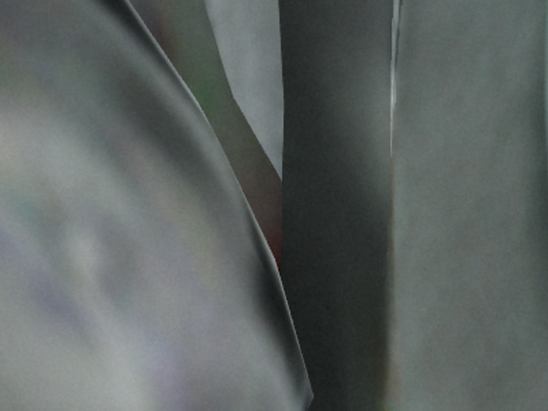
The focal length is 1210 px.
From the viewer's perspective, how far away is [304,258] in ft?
0.85

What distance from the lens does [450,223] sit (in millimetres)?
227

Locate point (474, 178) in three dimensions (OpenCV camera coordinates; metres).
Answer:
(0.037, -0.005, 0.226)

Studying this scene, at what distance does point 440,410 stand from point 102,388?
83 millimetres

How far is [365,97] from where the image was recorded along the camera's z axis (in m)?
0.20

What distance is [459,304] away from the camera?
0.24 meters

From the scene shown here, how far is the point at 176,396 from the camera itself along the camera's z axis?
0.20 meters

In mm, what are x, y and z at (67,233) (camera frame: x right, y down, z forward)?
(-30, 4, 178)

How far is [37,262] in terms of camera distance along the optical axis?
0.18 meters

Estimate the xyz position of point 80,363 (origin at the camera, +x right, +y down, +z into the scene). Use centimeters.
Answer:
(-3.0, 2.5, 19.0)

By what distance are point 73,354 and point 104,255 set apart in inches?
0.75

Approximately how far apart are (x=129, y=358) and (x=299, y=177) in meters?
0.07

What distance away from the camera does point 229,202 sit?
192mm

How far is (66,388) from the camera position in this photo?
0.19 metres

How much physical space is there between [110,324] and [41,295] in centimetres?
1.1

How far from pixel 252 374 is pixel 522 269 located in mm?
74

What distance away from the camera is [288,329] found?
8.22 inches
